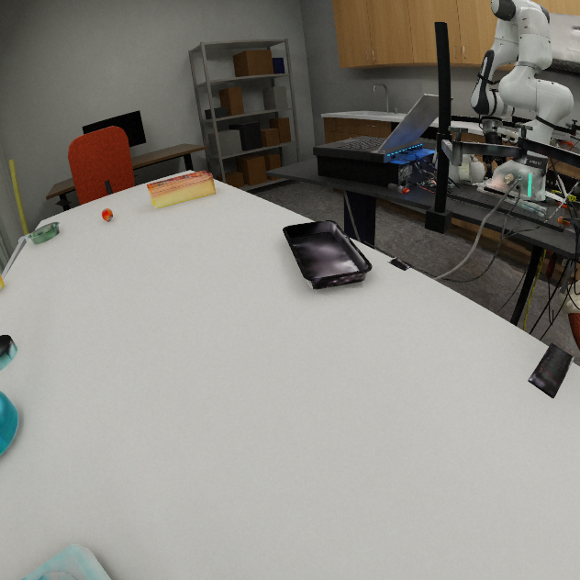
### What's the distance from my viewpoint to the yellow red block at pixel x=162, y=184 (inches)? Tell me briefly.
39.3 inches.

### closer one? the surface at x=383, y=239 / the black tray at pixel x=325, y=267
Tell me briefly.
The black tray at pixel x=325, y=267, it seems.

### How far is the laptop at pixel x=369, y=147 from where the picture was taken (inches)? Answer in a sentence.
I'd estimate 42.1 inches.

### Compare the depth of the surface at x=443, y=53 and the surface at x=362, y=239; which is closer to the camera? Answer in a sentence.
The surface at x=443, y=53 is the nearer one.

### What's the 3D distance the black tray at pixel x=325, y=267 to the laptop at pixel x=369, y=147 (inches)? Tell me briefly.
Around 27.9 inches.

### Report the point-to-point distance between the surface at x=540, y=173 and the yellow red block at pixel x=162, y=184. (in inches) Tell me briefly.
About 48.9 inches.

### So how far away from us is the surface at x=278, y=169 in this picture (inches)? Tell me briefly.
Close to 54.6 inches.

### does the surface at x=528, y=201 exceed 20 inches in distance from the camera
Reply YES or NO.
YES.

